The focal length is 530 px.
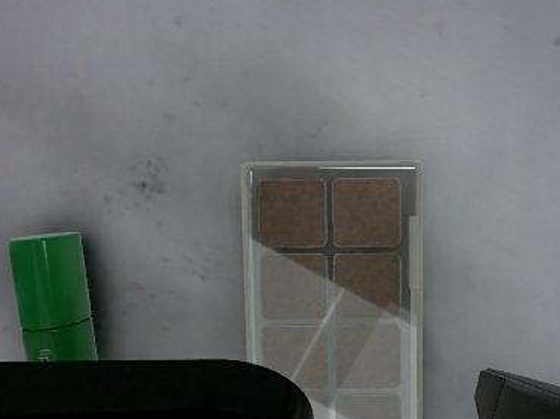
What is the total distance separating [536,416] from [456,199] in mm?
81

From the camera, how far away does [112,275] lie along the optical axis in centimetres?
18.0

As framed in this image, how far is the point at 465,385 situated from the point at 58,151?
15.3cm

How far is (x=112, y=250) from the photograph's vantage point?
0.589 feet

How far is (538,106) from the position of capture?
16.1 cm

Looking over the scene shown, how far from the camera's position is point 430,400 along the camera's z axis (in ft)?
0.560

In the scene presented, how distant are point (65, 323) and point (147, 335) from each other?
0.026 meters

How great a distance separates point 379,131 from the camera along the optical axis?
16.8 cm

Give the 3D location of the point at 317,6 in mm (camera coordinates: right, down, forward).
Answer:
(12, -63, 168)

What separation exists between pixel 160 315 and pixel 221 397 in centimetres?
15.9

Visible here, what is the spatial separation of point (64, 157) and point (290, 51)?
80 millimetres

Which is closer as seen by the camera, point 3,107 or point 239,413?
point 239,413

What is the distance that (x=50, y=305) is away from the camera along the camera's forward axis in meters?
0.163

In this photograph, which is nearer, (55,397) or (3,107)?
(55,397)

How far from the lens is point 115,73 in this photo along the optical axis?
0.176 metres

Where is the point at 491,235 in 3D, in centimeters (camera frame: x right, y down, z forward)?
(6.9, 0.9, 16.5)

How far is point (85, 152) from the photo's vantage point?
0.179 metres

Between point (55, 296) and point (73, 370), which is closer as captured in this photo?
point (73, 370)

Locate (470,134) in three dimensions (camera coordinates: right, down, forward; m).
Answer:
(0.061, -0.024, 0.164)

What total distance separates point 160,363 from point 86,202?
16.1 centimetres

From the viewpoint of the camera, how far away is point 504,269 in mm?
165
